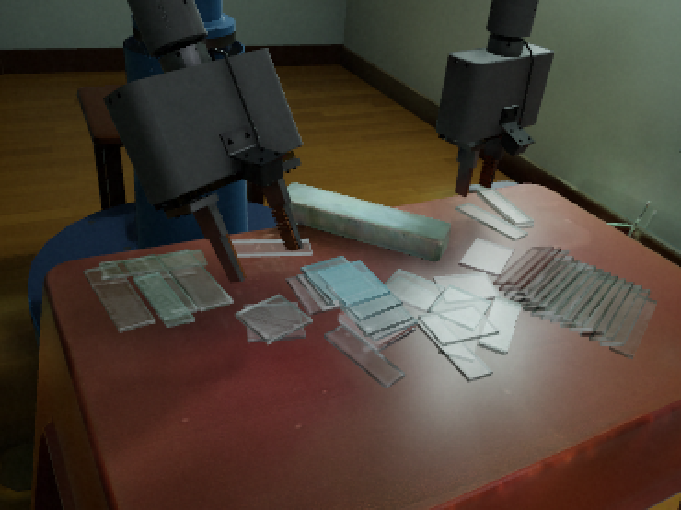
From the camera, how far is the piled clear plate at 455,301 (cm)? 60.6
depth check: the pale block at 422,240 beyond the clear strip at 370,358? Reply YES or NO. YES
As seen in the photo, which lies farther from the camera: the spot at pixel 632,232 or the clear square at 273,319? spot at pixel 632,232
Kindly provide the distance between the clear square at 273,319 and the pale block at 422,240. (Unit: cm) 19.7
